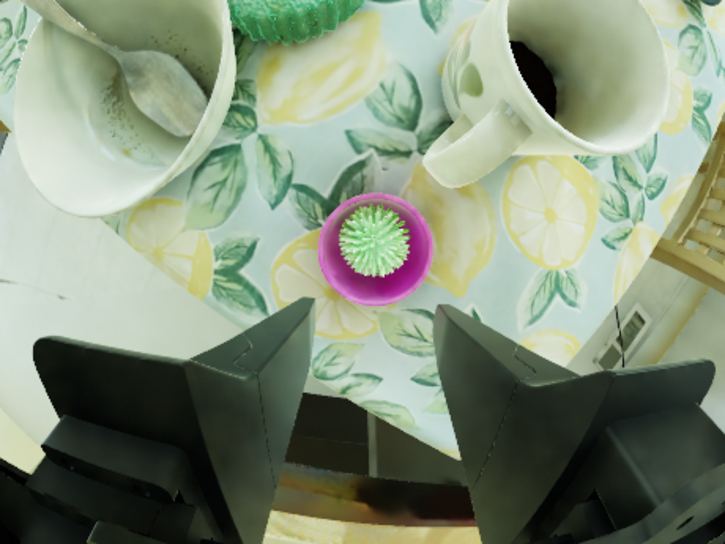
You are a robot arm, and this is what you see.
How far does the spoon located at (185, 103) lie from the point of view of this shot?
177 mm.
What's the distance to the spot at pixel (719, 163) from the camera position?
425 mm.
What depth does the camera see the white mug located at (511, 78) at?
103 mm.
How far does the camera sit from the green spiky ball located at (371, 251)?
182 mm.
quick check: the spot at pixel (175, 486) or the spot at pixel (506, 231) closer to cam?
The spot at pixel (175, 486).
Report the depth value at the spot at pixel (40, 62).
127 mm.
